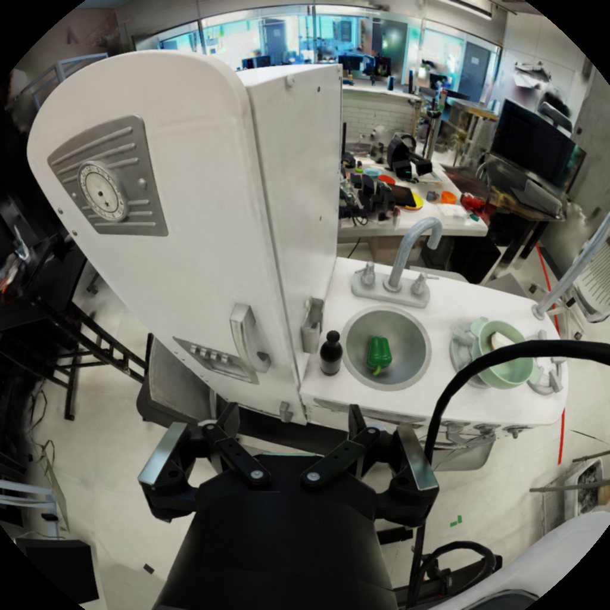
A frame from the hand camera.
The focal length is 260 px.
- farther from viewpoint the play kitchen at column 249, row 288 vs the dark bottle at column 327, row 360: dark bottle
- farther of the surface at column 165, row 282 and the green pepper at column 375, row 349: green pepper at column 375, row 349
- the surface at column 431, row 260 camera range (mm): 1560
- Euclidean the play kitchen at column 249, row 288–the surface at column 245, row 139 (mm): 114
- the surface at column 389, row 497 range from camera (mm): 93
